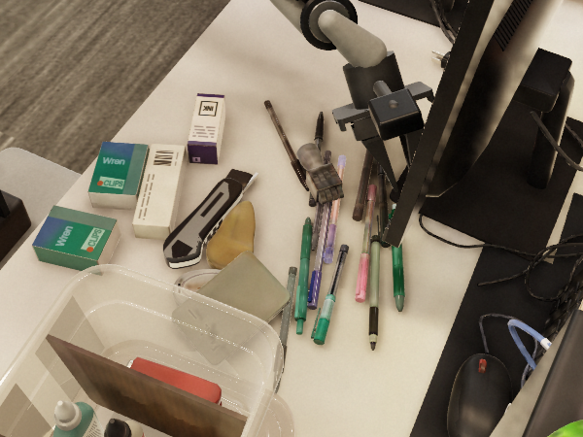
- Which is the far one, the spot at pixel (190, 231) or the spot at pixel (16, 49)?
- the spot at pixel (16, 49)
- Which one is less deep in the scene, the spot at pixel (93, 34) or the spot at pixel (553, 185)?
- the spot at pixel (553, 185)
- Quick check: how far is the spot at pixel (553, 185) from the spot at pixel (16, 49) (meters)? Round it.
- approximately 1.63 metres
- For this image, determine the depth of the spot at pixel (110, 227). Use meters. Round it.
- approximately 0.78 metres
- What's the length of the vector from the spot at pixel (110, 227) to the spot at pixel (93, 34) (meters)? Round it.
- approximately 1.44 metres
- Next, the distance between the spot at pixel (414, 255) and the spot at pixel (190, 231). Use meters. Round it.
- approximately 0.24 metres
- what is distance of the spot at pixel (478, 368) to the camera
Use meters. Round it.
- approximately 0.71 metres
